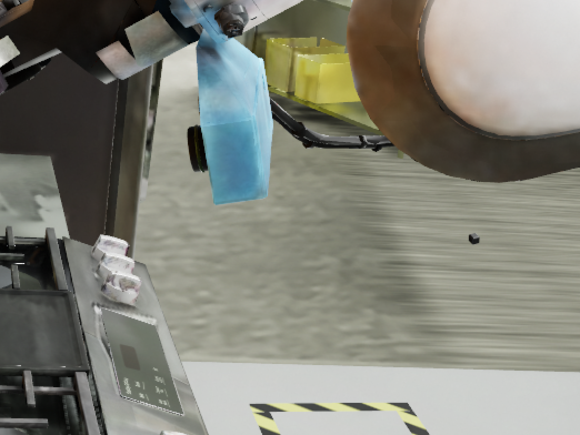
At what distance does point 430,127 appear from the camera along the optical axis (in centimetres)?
46.4

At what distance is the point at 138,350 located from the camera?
1.72 meters

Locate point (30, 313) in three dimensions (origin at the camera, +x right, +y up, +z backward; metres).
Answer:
(-0.323, -0.120, -1.691)

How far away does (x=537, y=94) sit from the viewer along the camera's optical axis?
45.2 centimetres

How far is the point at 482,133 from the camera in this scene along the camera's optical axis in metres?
0.46

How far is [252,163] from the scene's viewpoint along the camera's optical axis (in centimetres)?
54.5

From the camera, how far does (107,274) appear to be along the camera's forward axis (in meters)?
1.91

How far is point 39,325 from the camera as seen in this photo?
1659mm

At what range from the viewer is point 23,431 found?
1.50m

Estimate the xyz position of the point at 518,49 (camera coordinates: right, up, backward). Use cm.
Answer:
(7.4, 5.5, -44.7)

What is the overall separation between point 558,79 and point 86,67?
207 millimetres

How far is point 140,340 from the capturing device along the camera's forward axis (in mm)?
1751

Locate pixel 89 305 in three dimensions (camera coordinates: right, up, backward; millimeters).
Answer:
(-264, -117, -1792)
